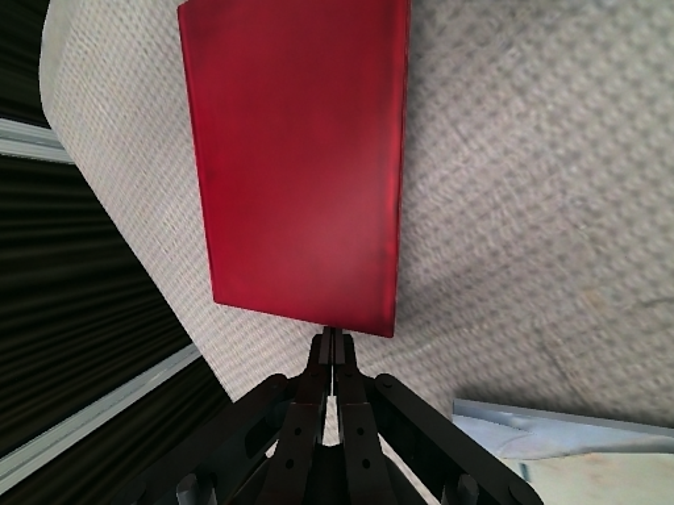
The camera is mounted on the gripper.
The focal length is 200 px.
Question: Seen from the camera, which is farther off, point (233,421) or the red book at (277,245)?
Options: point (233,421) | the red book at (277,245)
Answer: the red book at (277,245)

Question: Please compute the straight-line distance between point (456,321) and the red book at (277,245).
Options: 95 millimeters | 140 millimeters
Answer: 140 millimeters

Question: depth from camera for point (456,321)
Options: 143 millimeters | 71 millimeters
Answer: 143 millimeters

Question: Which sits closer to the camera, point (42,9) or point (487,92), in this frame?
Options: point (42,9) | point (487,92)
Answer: point (487,92)

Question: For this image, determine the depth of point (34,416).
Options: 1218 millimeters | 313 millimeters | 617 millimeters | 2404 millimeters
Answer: 313 millimeters

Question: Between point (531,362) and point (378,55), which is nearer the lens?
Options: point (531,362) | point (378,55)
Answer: point (378,55)

